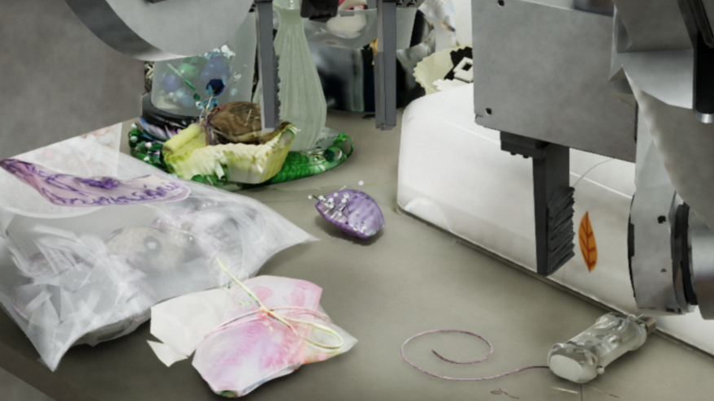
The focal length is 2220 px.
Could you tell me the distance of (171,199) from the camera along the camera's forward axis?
143.8cm

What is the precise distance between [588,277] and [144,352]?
291 mm

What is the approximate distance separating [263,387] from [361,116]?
1.546 feet

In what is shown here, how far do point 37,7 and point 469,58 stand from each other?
86.2 cm

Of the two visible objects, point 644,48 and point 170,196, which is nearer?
point 644,48

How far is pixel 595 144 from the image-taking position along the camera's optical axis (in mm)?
1215

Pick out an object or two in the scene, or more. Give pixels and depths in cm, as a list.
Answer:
- purple pincushion (352, 205): 150.8 cm

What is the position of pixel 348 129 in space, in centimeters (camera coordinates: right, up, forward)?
(-0.6, 5.5, 171.6)

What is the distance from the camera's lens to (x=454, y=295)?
1438 millimetres

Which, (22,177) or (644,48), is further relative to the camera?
(22,177)

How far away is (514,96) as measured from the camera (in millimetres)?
1231

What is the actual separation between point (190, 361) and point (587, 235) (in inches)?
10.61

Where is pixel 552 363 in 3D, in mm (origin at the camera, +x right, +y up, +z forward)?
(117, -97, 1326)

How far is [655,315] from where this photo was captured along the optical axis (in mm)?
995

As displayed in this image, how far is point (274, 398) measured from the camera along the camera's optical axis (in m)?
1.298

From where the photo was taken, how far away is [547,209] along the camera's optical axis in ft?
4.152

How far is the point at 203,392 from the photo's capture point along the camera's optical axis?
130.3cm

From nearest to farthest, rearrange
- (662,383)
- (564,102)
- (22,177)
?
(564,102) < (662,383) < (22,177)
